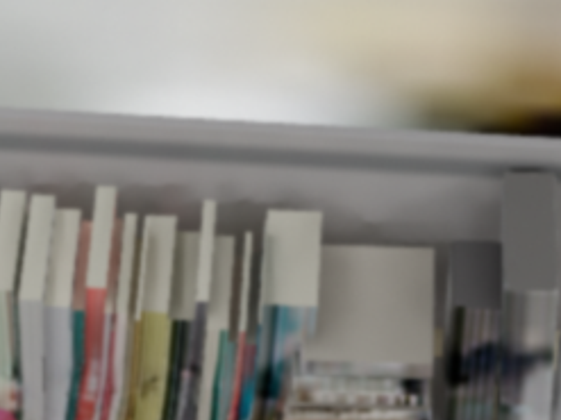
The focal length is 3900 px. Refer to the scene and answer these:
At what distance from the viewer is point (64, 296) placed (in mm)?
4418

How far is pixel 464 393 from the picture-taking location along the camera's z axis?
449.8 centimetres

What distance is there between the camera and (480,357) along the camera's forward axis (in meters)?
4.459

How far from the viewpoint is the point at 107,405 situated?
176.84 inches

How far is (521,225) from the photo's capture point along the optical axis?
4.464 metres

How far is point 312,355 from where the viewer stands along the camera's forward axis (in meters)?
4.435

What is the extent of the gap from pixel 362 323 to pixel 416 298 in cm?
7.6

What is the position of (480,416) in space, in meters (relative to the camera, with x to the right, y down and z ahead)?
(0.231, 0.239, 4.521)

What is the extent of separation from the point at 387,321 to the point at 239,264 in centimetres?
18.4

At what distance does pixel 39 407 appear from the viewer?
4.494m

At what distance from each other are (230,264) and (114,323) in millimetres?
164

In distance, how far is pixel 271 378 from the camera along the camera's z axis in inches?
177.22

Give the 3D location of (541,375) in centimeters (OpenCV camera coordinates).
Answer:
(29.8, 18.9, 446.3)

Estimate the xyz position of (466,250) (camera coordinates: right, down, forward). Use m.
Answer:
(0.213, 0.047, 4.486)

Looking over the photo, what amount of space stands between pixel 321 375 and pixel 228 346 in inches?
4.46

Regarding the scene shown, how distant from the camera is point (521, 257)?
442.4 centimetres

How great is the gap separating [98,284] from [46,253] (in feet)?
0.245

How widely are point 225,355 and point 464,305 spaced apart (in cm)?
27.5
